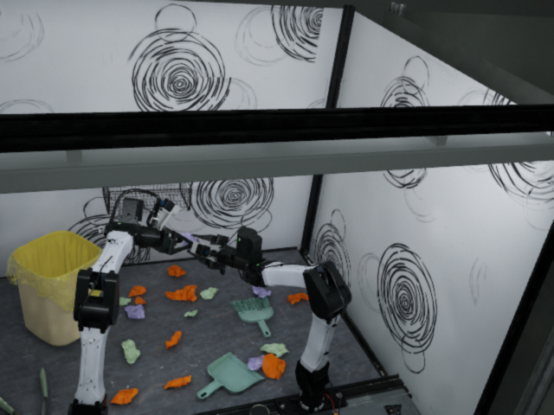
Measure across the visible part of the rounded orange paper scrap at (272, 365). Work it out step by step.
Physical size ~ 6.7 cm
Endpoints: (263, 360), (282, 372)
Apparent size = sqrt((282 - 263)**2 + (372 - 360)**2) = 22 px
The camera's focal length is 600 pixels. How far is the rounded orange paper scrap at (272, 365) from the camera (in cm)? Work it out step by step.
Distance from the camera = focal length * physical size / apparent size = 600 * 6.7 / 22 = 182.7 cm
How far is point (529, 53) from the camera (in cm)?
235.4
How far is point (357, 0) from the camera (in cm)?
319.4
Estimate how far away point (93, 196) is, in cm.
205.8
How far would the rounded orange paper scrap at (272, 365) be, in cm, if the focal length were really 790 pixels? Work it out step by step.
Distance from the camera = focal length * physical size / apparent size = 790 * 6.7 / 22 = 240.6 cm
